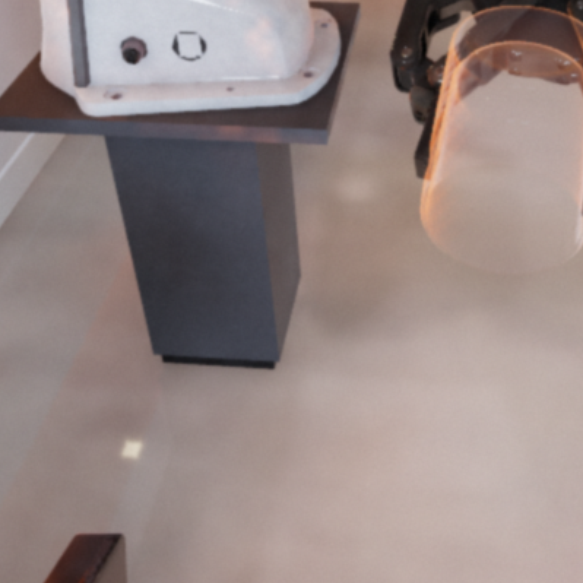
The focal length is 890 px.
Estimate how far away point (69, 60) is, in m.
0.612
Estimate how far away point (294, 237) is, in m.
0.835
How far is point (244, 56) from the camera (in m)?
0.619
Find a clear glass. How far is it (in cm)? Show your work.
Location: (477, 173)
Edge pixels: (497, 273), (530, 7)
Size in pixels = √((530 - 497)² + (273 - 7)²) = 268 px
Actual size ≈ 11.3 cm
Distance = focal length · actual size / size in pixels = 890 · 11.3 / 268 = 37.5 cm
